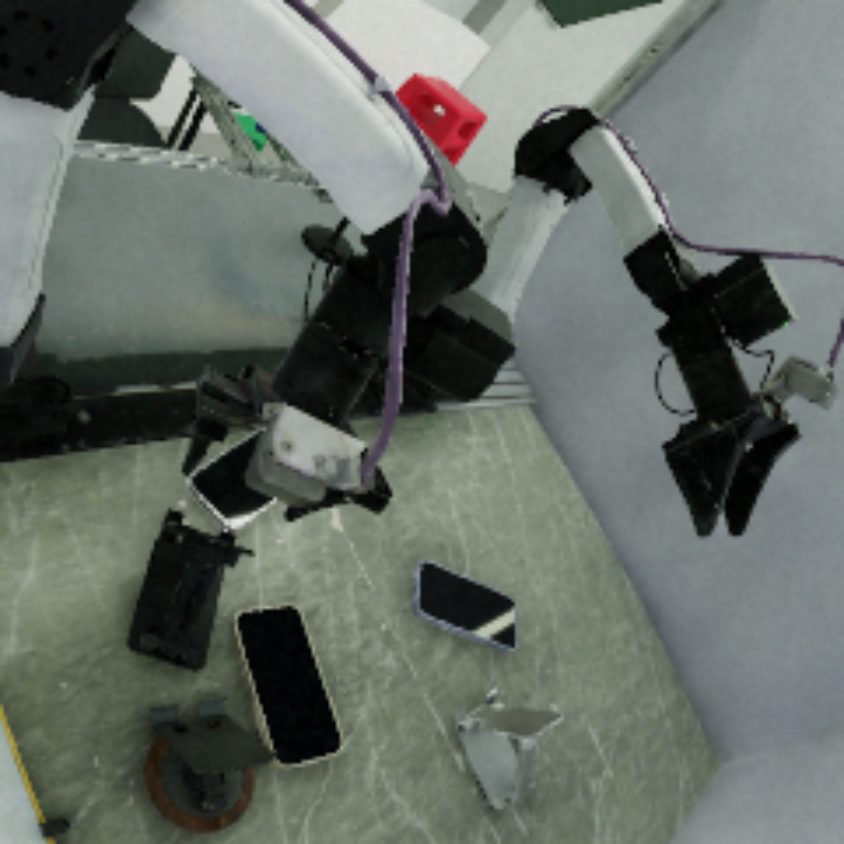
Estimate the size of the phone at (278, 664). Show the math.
True size ≈ 15.2 cm
Endpoints: (259, 606), (311, 763)
Size in the image = sqrt((311 - 259)^2 + (763 - 606)^2) = 165 px
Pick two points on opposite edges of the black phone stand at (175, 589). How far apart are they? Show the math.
True size ≈ 7.1 cm
Endpoints: (144, 577), (216, 606)
Size in the image = sqrt((216 - 144)^2 + (606 - 577)^2) = 78 px
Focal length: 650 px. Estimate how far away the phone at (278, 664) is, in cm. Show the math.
Depth = focal length * true size / size in the image = 650 * 15.2 / 165 = 59.9 cm
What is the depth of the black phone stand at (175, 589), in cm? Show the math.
Depth = focal length * true size / size in the image = 650 * 7.1 / 78 = 59.2 cm
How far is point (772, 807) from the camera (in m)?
0.682
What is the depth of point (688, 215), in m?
0.830
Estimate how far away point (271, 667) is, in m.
0.568
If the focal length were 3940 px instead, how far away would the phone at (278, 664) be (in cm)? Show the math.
Depth = focal length * true size / size in the image = 3940 * 15.2 / 165 = 363.0 cm
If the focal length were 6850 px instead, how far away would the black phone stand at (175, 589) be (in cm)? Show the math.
Depth = focal length * true size / size in the image = 6850 * 7.1 / 78 = 623.5 cm
